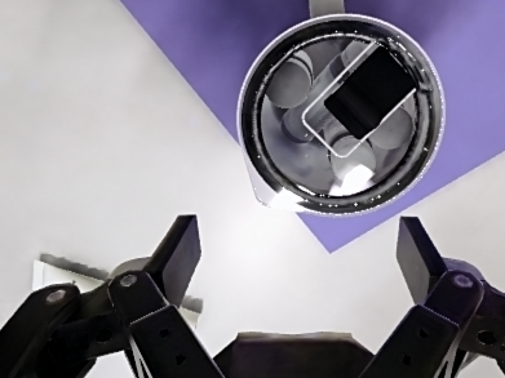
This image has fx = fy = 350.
Find the true width of the cup lid.
0.085 m.
Tell me the distance from the viewpoint to the cup lid.
0.150 m.
